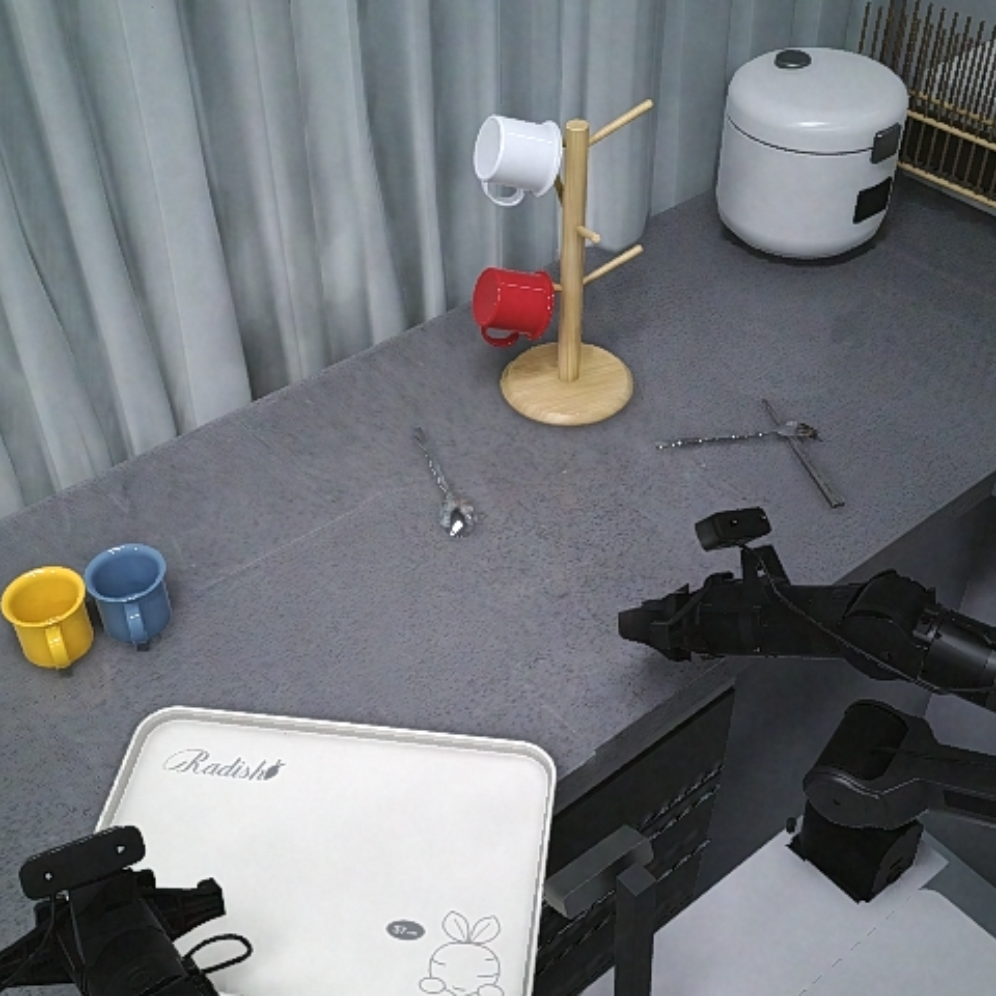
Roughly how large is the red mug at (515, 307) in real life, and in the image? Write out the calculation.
Physical size: about 8.8 cm
Opposite edges: (473, 307), (553, 307)
Size in pixels = 553 - 473 = 80 px
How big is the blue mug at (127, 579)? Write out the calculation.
Physical size: about 9.4 cm
Opposite edges: (112, 547), (154, 636)
Size in pixels = sqrt((154 - 112)^2 + (636 - 547)^2) = 98 px
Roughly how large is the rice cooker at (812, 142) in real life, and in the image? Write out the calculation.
Physical size: about 26.5 cm
Opposite edges: (798, 257), (824, 48)
Size in pixels = sqrt((824 - 798)^2 + (257 - 48)^2) = 211 px
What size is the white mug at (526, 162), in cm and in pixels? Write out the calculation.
Physical size: about 9.0 cm
Opposite edges: (473, 158), (559, 165)
Size in pixels = sqrt((559 - 473)^2 + (165 - 158)^2) = 86 px
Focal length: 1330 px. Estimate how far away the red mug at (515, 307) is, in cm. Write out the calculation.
Distance = focal length * physical size / size in pixels = 1330 * 8.8 / 80 = 146.3 cm
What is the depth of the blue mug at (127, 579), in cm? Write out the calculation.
Distance = focal length * physical size / size in pixels = 1330 * 9.4 / 98 = 127.6 cm
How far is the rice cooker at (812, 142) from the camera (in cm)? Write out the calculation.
Distance = focal length * physical size / size in pixels = 1330 * 26.5 / 211 = 167.0 cm
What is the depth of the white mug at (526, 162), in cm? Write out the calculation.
Distance = focal length * physical size / size in pixels = 1330 * 9.0 / 86 = 139.2 cm
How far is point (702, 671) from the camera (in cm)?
122.4
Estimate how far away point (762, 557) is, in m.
1.064
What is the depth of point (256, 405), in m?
1.530
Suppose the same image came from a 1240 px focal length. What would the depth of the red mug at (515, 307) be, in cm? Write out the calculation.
Distance = focal length * physical size / size in pixels = 1240 * 8.8 / 80 = 136.4 cm
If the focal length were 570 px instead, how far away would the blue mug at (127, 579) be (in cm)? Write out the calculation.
Distance = focal length * physical size / size in pixels = 570 * 9.4 / 98 = 54.7 cm
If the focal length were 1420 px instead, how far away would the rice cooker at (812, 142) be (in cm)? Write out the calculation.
Distance = focal length * physical size / size in pixels = 1420 * 26.5 / 211 = 178.3 cm
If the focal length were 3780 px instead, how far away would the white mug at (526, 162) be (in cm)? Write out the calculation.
Distance = focal length * physical size / size in pixels = 3780 * 9.0 / 86 = 395.6 cm
